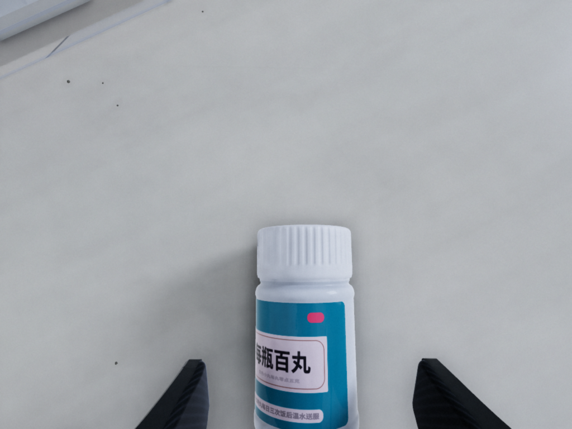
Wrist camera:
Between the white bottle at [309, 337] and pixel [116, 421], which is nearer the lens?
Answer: the white bottle at [309, 337]
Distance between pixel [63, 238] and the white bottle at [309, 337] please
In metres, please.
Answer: approx. 0.118 m
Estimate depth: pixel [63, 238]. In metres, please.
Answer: approx. 0.142 m
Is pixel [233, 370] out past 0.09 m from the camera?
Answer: yep
